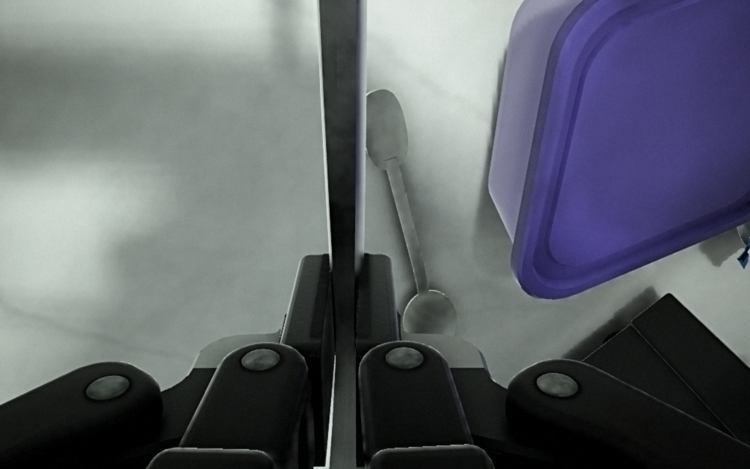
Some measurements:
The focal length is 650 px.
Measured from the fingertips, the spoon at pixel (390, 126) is 21.0cm away.
